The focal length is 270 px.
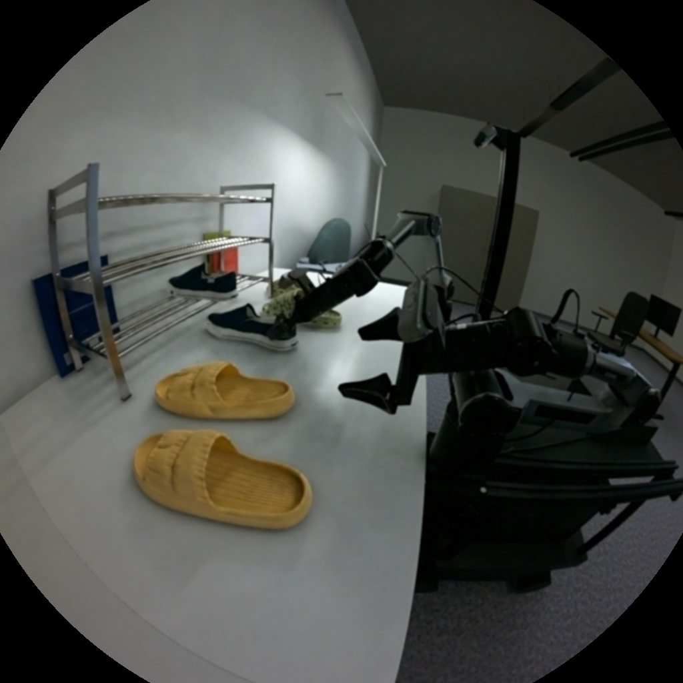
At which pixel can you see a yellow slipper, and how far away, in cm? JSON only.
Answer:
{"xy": [228, 489], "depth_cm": 26.5}

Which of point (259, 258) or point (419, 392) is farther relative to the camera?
point (259, 258)

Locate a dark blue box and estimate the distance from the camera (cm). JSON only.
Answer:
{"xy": [59, 344], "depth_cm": 36.5}

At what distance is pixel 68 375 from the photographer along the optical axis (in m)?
0.39

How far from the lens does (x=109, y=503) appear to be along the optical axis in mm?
208

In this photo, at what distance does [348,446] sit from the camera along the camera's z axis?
0.38 m

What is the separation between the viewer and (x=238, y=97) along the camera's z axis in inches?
27.74

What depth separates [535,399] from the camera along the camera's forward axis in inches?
10.61

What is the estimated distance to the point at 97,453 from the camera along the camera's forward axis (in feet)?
0.87

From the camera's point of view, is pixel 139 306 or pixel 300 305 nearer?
pixel 300 305

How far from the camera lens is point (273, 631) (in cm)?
13.7

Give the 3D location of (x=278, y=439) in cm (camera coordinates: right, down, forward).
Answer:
(-9.3, 14.6, 37.5)

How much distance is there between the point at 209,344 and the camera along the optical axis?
605 millimetres

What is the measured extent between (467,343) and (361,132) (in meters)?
1.46

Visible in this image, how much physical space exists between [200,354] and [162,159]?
603mm

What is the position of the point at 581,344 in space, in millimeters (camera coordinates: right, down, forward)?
(284, 4, 229)

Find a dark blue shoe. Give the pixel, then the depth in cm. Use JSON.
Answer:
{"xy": [227, 285], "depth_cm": 64.6}

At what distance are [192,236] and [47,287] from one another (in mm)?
547

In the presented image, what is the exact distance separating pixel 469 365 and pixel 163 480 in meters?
0.37

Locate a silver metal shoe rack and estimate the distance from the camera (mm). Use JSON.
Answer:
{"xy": [125, 269], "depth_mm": 411}
